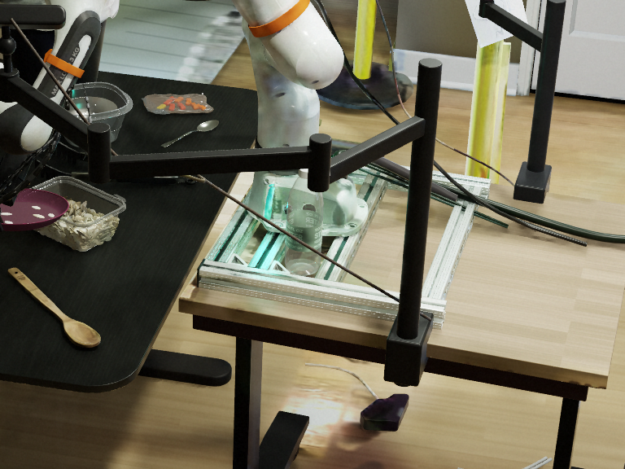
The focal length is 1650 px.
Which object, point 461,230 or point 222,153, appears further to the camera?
point 461,230

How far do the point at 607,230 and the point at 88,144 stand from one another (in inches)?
48.48

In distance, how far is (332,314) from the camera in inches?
111.22

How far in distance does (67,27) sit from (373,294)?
690 millimetres

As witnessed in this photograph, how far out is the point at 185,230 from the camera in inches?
124.60

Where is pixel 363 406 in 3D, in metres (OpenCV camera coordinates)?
(0.120, 0.405, 3.887)

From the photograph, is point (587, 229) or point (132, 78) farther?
point (132, 78)

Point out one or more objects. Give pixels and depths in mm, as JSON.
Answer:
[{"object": "brown wooden spoon", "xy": [79, 337], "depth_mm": 2813}, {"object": "clear plastic box", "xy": [111, 212], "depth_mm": 3073}]

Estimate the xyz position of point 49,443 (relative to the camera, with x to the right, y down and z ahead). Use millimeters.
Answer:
(-592, 469, 3711)

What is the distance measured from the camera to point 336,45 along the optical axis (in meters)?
2.808

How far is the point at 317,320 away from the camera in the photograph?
2807mm

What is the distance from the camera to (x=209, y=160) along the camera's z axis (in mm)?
2302

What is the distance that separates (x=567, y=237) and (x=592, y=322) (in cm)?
26.0

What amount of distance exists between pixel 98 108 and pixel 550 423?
128.3 centimetres

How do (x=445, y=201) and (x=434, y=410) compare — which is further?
(x=434, y=410)

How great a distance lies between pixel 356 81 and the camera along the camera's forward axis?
304.7 centimetres

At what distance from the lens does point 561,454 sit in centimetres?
311.6

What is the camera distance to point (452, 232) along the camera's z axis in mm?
3017
